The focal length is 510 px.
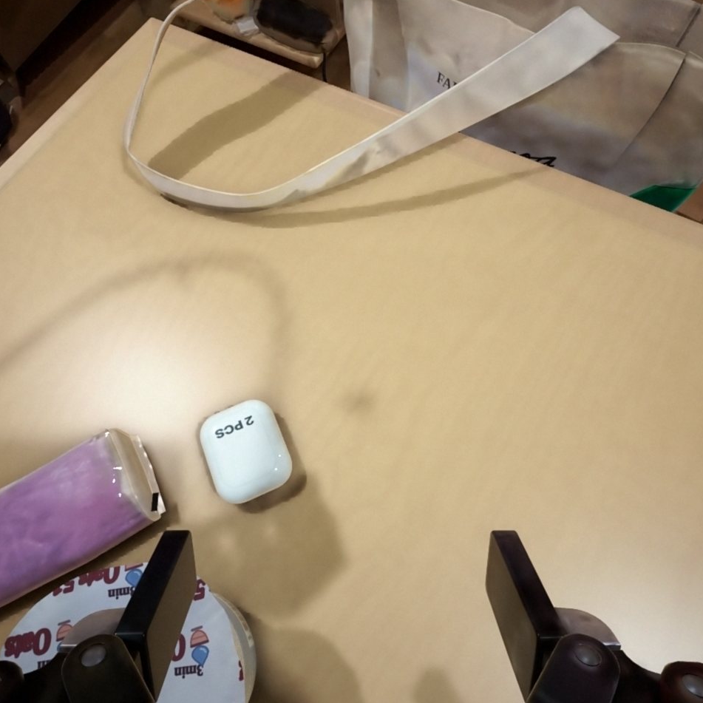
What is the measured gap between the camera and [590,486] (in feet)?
0.934

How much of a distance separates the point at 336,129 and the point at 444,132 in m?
0.098

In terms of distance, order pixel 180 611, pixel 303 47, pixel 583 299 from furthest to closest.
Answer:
pixel 303 47 → pixel 583 299 → pixel 180 611

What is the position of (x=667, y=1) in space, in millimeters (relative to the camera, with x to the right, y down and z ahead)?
(228, -253, 372)

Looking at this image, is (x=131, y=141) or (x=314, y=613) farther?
(x=131, y=141)

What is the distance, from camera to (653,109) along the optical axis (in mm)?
352

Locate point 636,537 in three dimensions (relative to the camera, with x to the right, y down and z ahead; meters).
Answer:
(0.151, 0.098, 0.274)

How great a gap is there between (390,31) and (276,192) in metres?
0.196

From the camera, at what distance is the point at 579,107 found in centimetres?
37.1

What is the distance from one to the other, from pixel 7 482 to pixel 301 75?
0.365 m

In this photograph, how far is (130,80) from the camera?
0.424 meters

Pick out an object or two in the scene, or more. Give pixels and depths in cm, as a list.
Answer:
- white earbud case (251, 444): 28.1 cm
- purple tissue pack (5, 531): 26.8 cm

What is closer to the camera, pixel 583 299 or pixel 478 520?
pixel 478 520

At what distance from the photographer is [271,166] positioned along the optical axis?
382 mm

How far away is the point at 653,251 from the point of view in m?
0.338

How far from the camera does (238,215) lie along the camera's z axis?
36.6 cm

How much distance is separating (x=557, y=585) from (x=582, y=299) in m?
0.171

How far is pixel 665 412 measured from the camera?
0.298 metres
